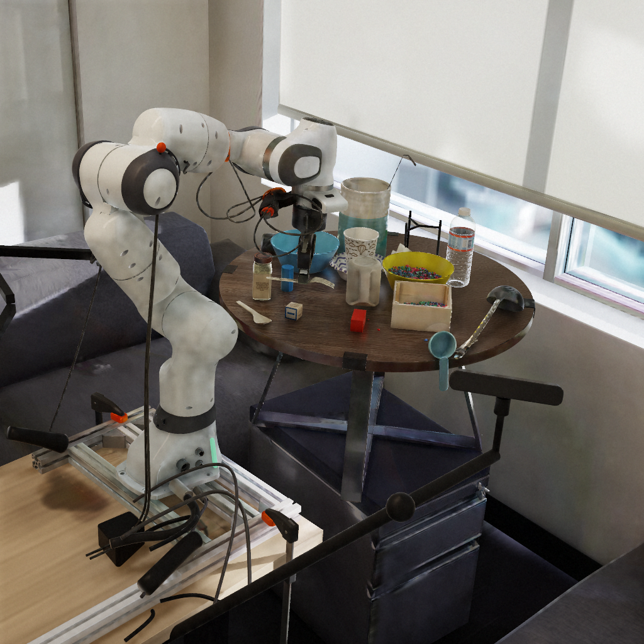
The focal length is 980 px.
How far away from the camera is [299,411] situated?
2.689m

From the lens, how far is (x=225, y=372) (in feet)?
10.913

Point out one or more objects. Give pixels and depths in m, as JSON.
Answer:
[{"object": "teal scoop", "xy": [446, 341], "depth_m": 2.122}, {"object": "yellow bowl", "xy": [417, 268], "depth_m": 2.464}, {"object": "wooden box", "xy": [412, 307], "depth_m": 2.194}, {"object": "cream pitcher", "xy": [368, 288], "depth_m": 2.265}, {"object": "water bottle", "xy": [465, 245], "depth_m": 2.388}]

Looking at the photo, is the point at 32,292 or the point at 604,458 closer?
the point at 604,458

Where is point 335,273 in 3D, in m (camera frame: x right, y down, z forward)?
(0.034, -0.123, 2.489)

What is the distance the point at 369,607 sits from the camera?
2.458 metres

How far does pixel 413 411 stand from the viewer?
2717 millimetres

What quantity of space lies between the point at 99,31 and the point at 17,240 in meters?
0.797

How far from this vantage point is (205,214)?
2135 millimetres

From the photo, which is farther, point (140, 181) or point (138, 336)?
point (138, 336)

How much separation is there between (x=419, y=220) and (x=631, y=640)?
62.48 inches

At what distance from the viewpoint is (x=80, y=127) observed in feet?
11.569

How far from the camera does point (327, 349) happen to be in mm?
2119

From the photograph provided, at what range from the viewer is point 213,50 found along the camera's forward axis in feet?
12.306

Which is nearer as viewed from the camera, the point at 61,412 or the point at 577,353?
the point at 577,353

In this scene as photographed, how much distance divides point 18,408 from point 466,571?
1.463 metres

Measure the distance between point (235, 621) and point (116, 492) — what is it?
93.8 cm

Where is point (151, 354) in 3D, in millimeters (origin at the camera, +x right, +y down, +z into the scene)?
(-590, 112, 3413)
